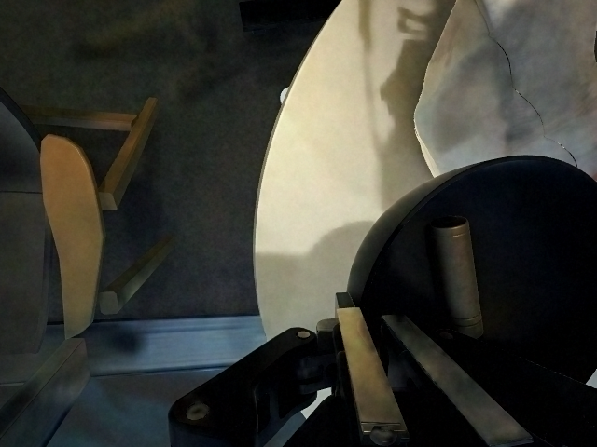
**Question:** Of the two, the small torch located at (461,275) and the spot at (242,309), which is closest to the camera? Use a full sentence.
**Answer:** Out of the small torch located at (461,275) and the spot at (242,309), closest to the camera is the small torch located at (461,275).

**Question:** nearer the camera? the spot at (211,170) or the spot at (476,346)
Use a full sentence.
**Answer:** When the spot at (211,170) and the spot at (476,346) are compared by distance to the camera, the closer is the spot at (476,346).

**Question:** What margin of depth does the spot at (2,381) have over the spot at (478,243)? Use a full sentence.
**Answer:** The distance from the camera to the spot at (2,381) minus the distance to the spot at (478,243) comes out to 84.6 cm.

